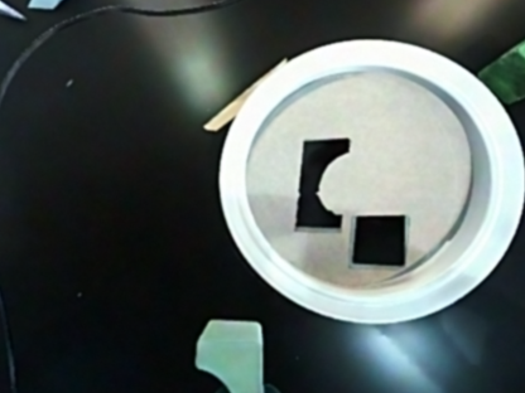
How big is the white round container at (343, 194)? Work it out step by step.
True size ≈ 17.7 cm
Edge pixels: (326, 316), (416, 46)
Size in the image = sqrt((416 - 326)^2 + (316 - 46)^2) = 285 px
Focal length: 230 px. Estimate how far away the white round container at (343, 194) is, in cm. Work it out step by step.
Depth = focal length * true size / size in the image = 230 * 17.7 / 285 = 14.3 cm
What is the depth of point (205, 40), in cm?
20.2
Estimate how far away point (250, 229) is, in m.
0.15
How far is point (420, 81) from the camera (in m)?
0.15
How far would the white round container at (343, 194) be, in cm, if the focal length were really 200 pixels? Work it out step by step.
Depth = focal length * true size / size in the image = 200 * 17.7 / 285 = 12.4 cm
